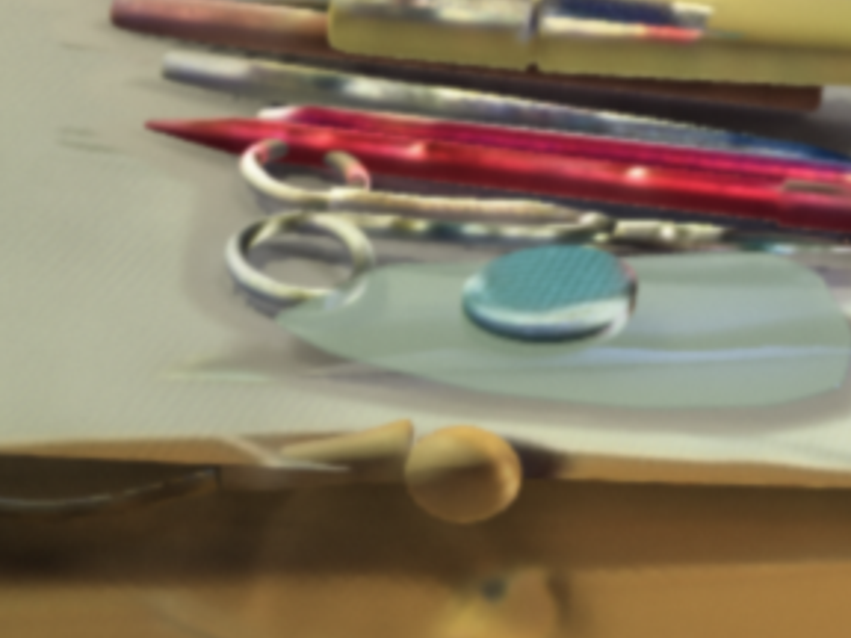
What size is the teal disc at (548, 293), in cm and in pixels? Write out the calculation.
True size ~ 3.1 cm
Opposite edges: (461, 293), (638, 293)
Size in pixels = 638 - 461 = 177 px
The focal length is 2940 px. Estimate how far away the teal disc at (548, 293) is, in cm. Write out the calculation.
Distance from the camera = focal length * true size / size in pixels = 2940 * 3.1 / 177 = 51.5 cm
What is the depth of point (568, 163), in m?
0.550
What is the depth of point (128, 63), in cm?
56.9
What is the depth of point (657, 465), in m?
0.485
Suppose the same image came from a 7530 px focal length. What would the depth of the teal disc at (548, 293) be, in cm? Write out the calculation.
Distance from the camera = focal length * true size / size in pixels = 7530 * 3.1 / 177 = 131.9 cm
